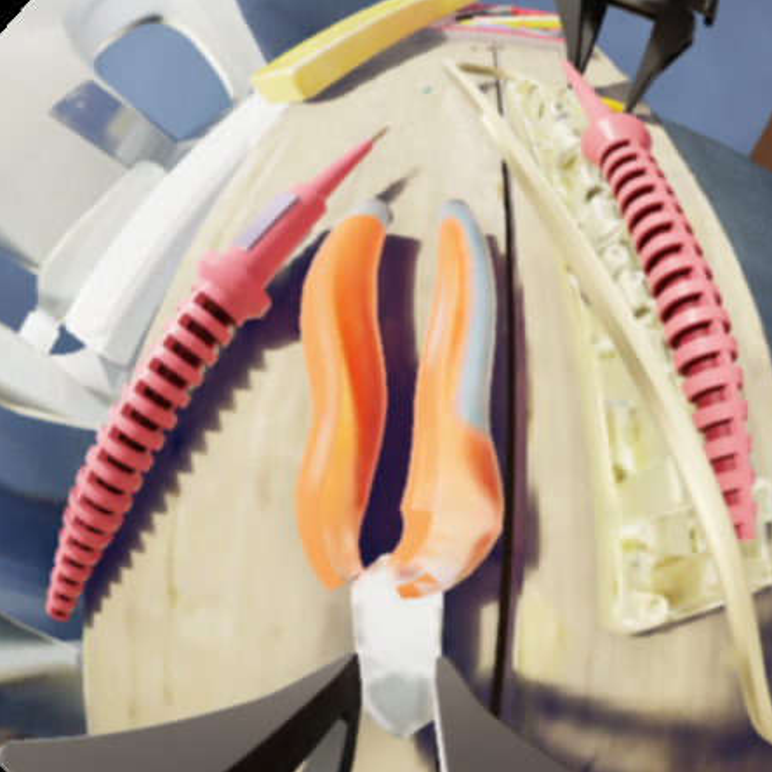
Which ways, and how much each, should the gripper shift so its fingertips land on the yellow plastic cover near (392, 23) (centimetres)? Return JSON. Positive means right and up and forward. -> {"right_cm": -2.8, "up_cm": 35.2, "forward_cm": 13.1}
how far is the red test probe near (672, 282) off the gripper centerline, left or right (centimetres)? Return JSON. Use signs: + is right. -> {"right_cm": 7.6}
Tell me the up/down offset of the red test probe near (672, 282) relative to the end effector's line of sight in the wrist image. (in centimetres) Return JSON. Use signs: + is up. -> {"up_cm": 9.7}
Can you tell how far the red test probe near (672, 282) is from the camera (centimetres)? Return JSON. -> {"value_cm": 9.6}
